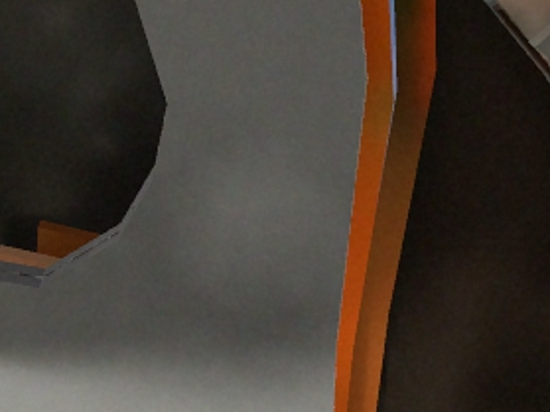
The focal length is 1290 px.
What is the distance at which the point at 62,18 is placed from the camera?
15.9cm

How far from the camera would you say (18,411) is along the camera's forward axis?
0.515ft

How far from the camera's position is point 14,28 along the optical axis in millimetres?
159

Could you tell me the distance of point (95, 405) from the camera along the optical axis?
0.157 m

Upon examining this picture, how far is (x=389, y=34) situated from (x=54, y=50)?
4.2 centimetres

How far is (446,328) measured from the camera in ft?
0.572

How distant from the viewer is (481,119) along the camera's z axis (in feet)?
0.545

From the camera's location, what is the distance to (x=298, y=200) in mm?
151

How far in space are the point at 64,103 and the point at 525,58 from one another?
0.191 feet

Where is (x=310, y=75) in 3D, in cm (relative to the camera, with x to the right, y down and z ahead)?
(0.4, -1.5, 14.7)

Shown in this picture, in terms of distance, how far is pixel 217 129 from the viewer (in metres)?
0.148

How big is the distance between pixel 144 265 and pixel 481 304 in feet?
0.158

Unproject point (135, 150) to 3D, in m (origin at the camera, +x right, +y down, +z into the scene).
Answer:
(-0.018, -0.007, 0.164)

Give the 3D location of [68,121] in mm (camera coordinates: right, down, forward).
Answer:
(-26, -11, 163)

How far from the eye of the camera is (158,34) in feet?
0.474
